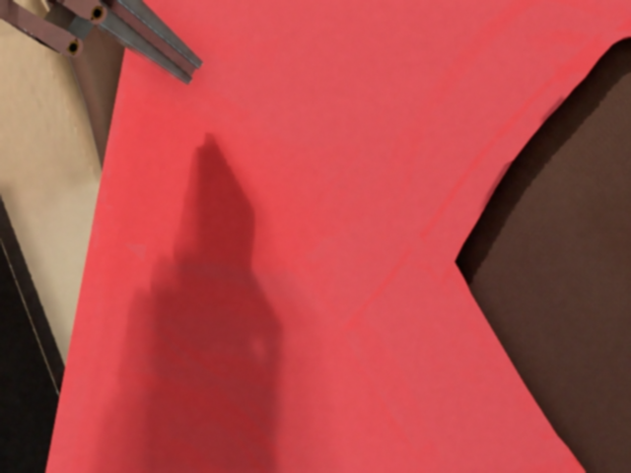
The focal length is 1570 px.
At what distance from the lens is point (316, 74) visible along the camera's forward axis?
0.768m

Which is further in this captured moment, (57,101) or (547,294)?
(57,101)

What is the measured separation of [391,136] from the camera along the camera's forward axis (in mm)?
769

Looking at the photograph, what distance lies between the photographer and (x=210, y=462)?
0.752m

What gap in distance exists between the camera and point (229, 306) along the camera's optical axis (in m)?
0.758

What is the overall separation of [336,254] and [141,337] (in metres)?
0.103

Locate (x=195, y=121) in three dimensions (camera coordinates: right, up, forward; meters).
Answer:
(-0.058, 0.056, 0.763)

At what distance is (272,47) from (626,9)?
0.178 m

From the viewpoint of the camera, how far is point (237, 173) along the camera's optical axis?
76.2 centimetres

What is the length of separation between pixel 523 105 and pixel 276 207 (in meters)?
0.132

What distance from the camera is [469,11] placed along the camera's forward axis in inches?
30.56

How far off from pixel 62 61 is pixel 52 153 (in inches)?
3.95

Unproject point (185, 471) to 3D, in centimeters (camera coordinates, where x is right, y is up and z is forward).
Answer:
(-6.2, -11.3, 75.1)

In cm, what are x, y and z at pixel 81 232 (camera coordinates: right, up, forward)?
(-25.2, 0.5, 168.7)

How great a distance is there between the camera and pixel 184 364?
0.754m

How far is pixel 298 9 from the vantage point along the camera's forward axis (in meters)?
0.770

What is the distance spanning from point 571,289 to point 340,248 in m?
0.118

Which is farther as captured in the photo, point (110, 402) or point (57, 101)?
point (57, 101)

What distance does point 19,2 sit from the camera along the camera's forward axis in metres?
1.693

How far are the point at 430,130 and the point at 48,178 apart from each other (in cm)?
97.8
